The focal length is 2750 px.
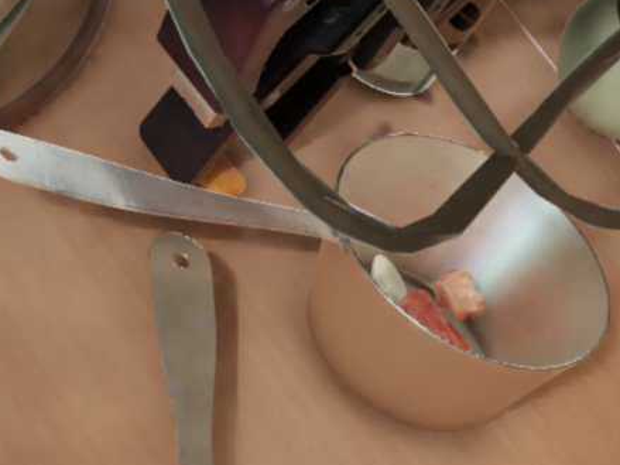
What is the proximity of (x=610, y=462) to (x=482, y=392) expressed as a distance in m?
0.067

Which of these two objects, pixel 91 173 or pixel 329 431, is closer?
pixel 91 173

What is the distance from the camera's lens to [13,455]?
2.177 ft

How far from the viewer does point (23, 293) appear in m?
0.704

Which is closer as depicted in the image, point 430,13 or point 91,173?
point 91,173

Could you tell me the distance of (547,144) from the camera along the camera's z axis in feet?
2.825

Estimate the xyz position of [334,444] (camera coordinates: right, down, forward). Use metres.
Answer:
(0.006, 0.055, 0.720)

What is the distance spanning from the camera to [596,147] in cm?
87.3

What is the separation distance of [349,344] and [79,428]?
8.2 centimetres

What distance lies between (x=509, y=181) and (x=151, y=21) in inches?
4.74

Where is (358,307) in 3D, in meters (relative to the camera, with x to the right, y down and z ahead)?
(0.012, 0.019, 0.713)

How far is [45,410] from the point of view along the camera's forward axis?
26.74 inches

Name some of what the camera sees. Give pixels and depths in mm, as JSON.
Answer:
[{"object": "small measuring cup", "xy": [187, 376], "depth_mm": 666}]

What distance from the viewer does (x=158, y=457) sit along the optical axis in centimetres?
68.6

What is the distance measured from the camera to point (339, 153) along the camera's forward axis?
80.8cm

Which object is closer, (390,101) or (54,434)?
(54,434)

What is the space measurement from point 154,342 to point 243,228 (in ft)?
0.201

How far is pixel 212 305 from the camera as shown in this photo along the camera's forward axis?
27.00 inches
